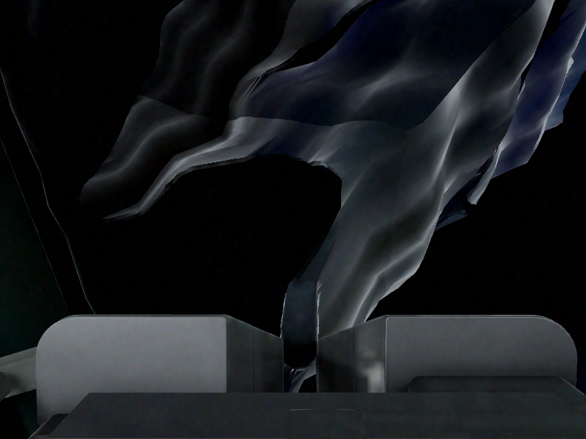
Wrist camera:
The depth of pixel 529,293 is 0.368 meters.
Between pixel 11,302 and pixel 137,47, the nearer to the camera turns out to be pixel 137,47.
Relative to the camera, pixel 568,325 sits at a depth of 0.371 meters.
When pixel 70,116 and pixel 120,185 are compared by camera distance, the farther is pixel 70,116.
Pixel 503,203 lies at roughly 0.355 meters from the camera.
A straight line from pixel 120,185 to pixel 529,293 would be 0.277 meters long.
